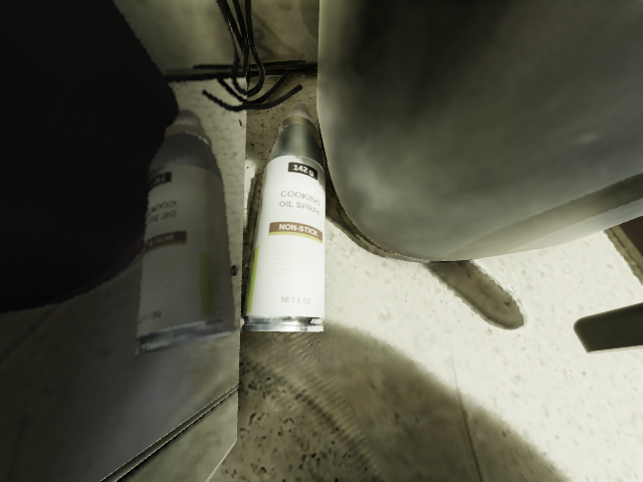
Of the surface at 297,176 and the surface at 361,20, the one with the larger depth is the surface at 297,176.
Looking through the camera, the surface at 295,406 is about 14.2 cm away.
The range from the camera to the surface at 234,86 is 18.4 cm.
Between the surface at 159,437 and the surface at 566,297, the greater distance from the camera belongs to the surface at 566,297.
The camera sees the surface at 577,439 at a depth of 13.7 cm.
